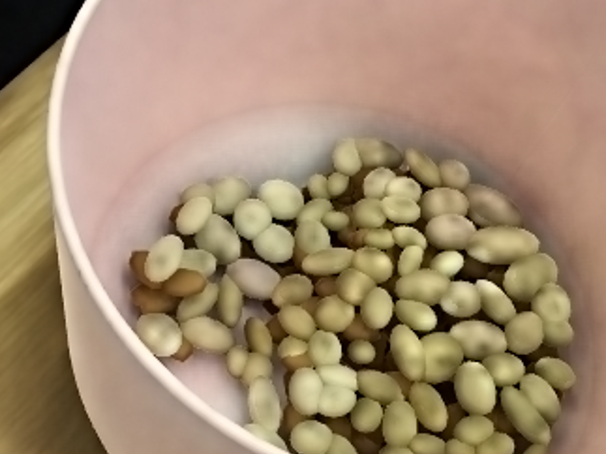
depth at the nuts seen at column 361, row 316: 27.5 cm.
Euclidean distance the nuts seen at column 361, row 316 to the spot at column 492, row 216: 3.8 cm.
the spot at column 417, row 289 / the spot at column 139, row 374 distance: 10.2 cm.
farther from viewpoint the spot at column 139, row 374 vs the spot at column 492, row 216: The spot at column 492, row 216.
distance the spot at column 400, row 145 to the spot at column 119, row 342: 13.4 cm.
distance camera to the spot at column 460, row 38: 27.3 cm.
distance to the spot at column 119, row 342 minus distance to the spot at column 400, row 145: -11.9 cm.
